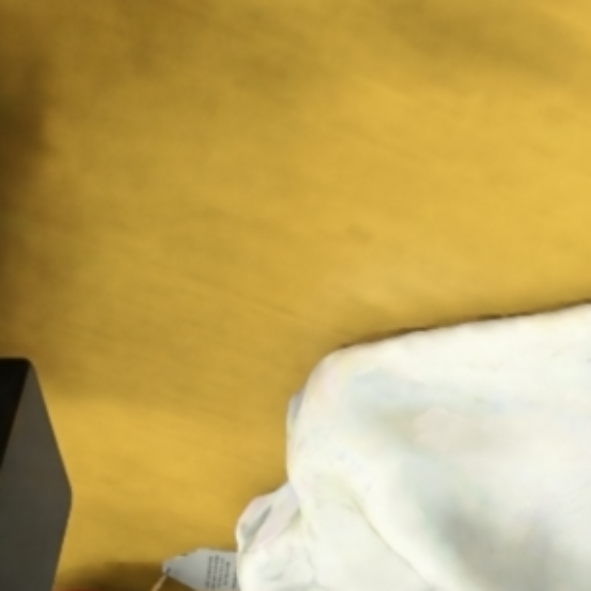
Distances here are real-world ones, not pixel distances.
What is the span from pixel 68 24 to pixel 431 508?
0.173 metres

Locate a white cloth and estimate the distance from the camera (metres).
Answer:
(584, 433), 0.396 metres

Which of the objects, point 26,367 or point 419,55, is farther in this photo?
point 419,55

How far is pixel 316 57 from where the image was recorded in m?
0.339

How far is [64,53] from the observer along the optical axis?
1.129 ft

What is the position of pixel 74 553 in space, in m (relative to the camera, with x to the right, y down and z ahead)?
(-0.085, 0.100, 0.514)

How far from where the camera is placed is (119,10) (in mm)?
333

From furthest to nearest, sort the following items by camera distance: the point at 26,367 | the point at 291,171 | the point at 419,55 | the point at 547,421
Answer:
the point at 547,421
the point at 291,171
the point at 419,55
the point at 26,367

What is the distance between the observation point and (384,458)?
38.7 cm

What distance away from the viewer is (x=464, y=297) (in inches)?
15.76

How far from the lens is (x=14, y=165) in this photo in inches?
14.69

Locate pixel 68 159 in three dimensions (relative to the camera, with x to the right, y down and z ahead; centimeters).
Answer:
(-6.3, -3.8, 37.0)

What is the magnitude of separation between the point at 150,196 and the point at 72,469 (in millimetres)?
138

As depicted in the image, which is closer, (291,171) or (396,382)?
(291,171)

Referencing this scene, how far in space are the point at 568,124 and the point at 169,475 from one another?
0.678ft

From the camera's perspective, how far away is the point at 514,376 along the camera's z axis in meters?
0.399

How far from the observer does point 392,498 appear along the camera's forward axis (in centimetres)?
38.5

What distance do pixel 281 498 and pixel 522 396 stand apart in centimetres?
10.3
